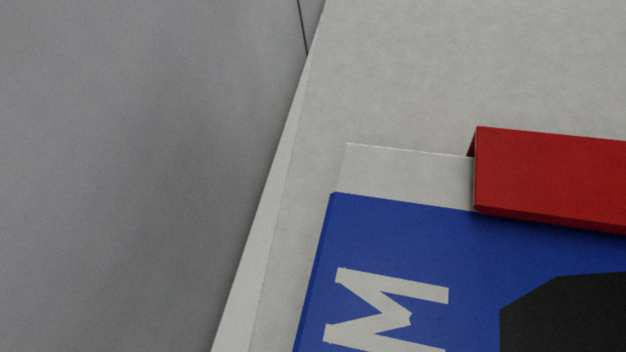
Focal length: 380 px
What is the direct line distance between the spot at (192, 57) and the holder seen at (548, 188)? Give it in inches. They're about 6.9 inches apart.
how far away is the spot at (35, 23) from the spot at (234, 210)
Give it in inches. Roughly 6.7 inches.
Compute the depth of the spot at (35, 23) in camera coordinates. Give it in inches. It's 4.4 inches away.
